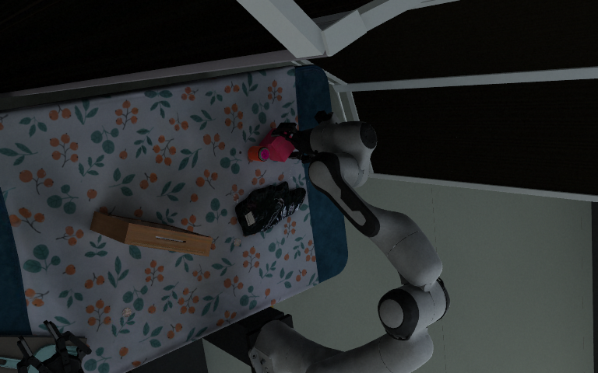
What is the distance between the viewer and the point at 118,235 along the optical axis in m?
1.284

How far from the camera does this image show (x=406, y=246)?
1.354 m

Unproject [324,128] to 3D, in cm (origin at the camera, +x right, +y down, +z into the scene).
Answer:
(6.9, -15.8, 154.0)

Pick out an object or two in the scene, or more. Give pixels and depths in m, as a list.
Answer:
- orange cylinder [257,153]: 1.662 m

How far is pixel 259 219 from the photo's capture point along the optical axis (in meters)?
1.727

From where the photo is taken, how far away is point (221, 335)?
193.0cm

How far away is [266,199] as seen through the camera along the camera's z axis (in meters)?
1.736

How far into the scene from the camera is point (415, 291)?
1.348m

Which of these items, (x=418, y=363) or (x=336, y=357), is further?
(x=336, y=357)

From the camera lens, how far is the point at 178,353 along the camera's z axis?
2255mm

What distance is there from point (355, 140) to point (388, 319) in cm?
45.6

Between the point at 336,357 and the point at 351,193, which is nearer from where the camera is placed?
the point at 351,193

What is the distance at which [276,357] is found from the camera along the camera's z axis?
1703mm

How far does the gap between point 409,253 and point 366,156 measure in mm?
286

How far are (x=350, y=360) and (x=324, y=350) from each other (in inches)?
6.87

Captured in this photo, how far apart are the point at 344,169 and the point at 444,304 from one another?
417 millimetres

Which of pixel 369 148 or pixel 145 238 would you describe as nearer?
pixel 145 238

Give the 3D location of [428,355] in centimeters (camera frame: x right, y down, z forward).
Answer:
(31.3, 40.9, 136.8)
